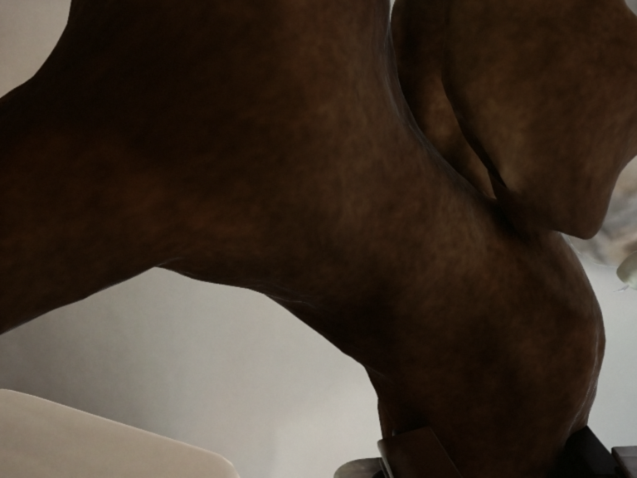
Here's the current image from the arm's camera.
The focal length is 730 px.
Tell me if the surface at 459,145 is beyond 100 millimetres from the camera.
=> Yes
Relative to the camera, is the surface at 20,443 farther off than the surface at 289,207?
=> Yes
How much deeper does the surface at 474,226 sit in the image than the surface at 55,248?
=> 21 millimetres
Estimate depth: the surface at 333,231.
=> 105 millimetres
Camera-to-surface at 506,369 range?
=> 126 millimetres
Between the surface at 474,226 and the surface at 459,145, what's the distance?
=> 34 millimetres
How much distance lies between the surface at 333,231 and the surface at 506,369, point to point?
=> 44 millimetres
